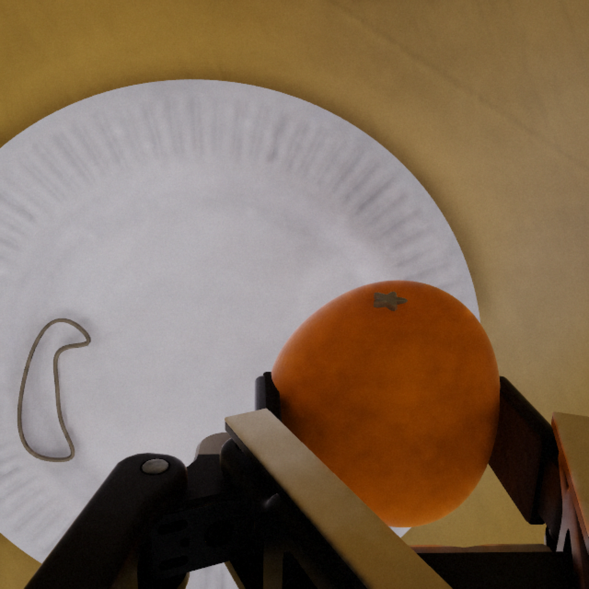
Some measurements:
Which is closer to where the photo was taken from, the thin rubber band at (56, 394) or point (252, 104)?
point (252, 104)
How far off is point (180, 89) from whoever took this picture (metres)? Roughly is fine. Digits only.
0.20
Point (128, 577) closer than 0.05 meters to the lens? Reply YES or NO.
NO
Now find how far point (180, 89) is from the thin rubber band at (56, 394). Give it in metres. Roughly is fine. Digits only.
0.13
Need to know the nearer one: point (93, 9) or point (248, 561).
point (248, 561)
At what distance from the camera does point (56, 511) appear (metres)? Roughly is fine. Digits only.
0.25
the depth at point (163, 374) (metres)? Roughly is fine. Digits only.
0.25
